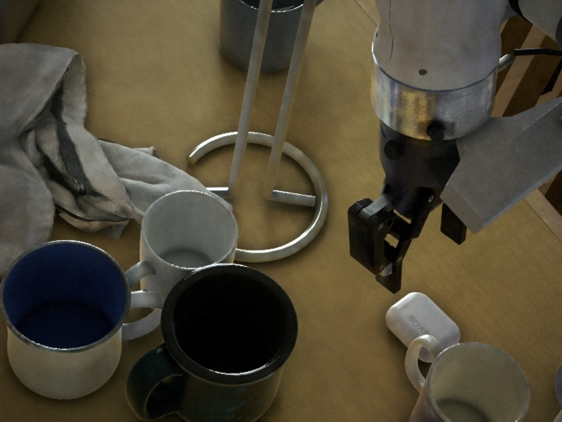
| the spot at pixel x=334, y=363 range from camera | 119.2 cm |
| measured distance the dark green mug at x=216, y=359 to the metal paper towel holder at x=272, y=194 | 16.6 cm |
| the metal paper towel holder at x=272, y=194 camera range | 126.3 cm |
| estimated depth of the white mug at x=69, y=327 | 117.4 cm |
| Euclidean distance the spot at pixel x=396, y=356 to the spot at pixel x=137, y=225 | 24.6 cm |
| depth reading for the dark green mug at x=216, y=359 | 117.4 cm |
